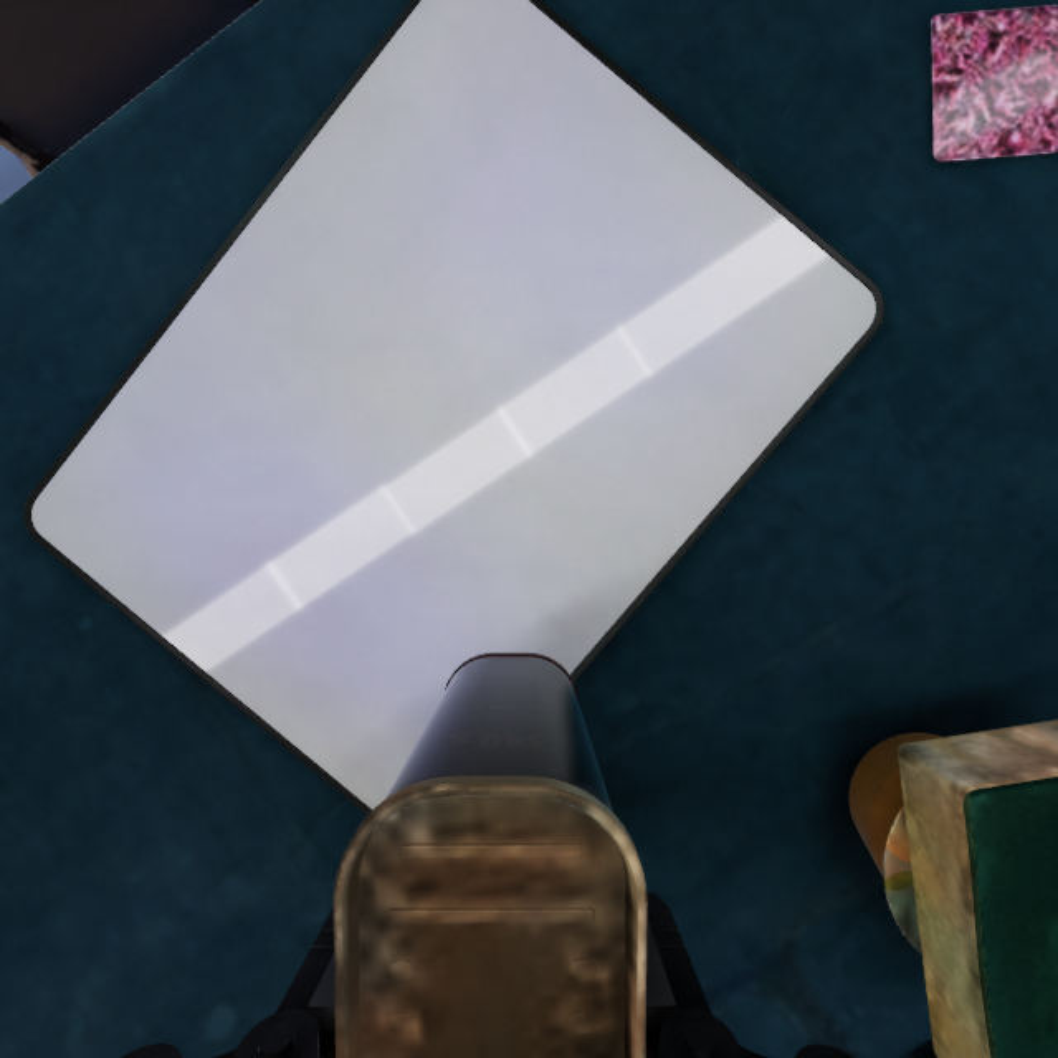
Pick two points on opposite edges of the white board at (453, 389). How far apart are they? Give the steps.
Actual size ≈ 30.4 cm
Edges: (206, 681), (682, 120)
Size in the image = √((682 − 206)² + (681 − 120)²) = 736 px
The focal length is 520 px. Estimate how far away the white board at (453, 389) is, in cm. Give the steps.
Distance from the camera = focal length × actual size / size in the image = 520 × 30.4 / 736 = 21.5 cm
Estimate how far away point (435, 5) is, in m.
0.207
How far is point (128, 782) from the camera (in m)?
0.232
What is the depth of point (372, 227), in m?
0.212
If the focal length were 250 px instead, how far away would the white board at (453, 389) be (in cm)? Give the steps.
Distance from the camera = focal length × actual size / size in the image = 250 × 30.4 / 736 = 10.3 cm
